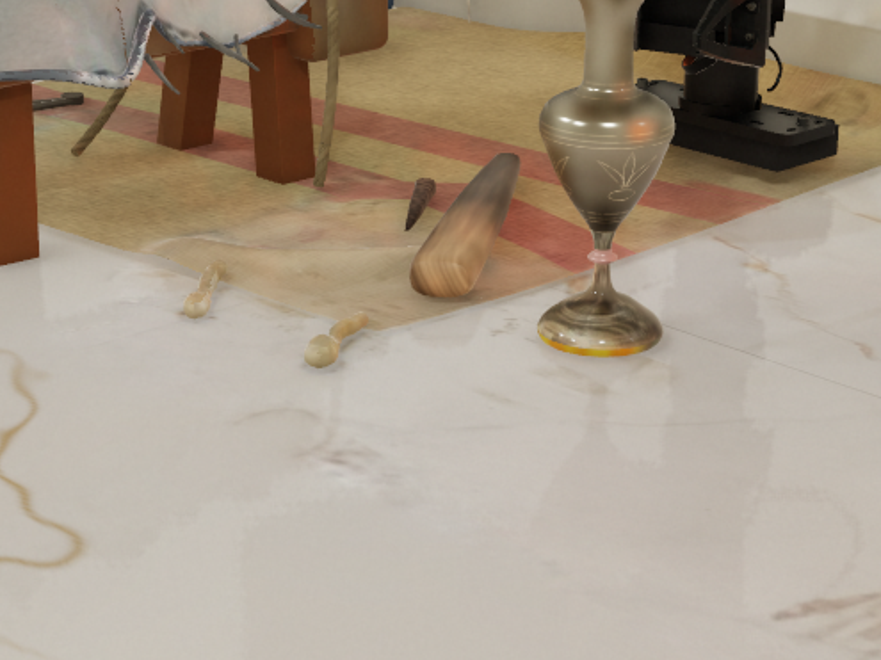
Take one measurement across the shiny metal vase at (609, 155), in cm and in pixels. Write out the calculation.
Actual size ≈ 7.3 cm
Opposite edges: (548, 153), (663, 157)
Size in the image = √((663 − 548)² + (157 − 153)²) = 115 px
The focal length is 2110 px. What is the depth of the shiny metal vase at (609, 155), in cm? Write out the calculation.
Distance from the camera = focal length × actual size ÷ size in the image = 2110 × 7.3 ÷ 115 = 133.9 cm
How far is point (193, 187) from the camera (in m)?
1.71
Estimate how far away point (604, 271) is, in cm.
138.8
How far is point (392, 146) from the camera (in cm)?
183.3
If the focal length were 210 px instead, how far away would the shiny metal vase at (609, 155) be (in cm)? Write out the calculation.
Distance from the camera = focal length × actual size ÷ size in the image = 210 × 7.3 ÷ 115 = 13.3 cm
